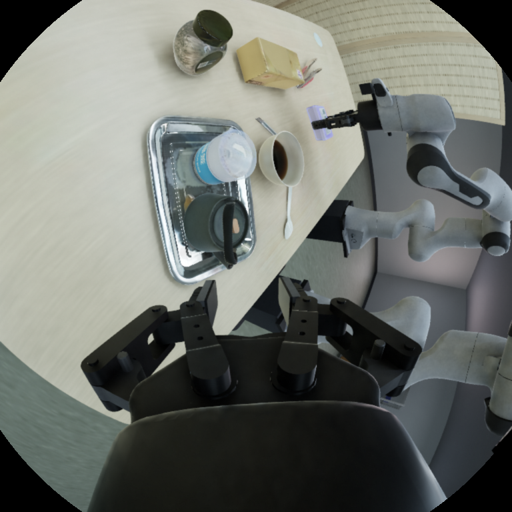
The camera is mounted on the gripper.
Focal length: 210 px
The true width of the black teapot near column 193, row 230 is 10 cm.
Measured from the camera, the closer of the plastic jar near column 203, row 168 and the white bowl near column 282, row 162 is the plastic jar.
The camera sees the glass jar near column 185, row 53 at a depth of 20 cm.
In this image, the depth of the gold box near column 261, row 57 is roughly 28 cm.
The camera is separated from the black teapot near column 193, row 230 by 30 cm.
